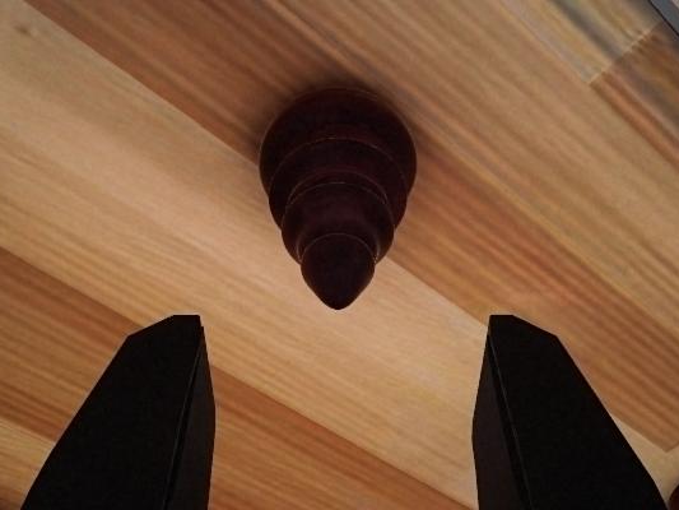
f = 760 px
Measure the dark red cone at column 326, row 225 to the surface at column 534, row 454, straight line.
57 mm
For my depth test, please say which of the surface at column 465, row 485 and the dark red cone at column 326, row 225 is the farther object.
the surface at column 465, row 485
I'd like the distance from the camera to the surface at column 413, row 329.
202 mm
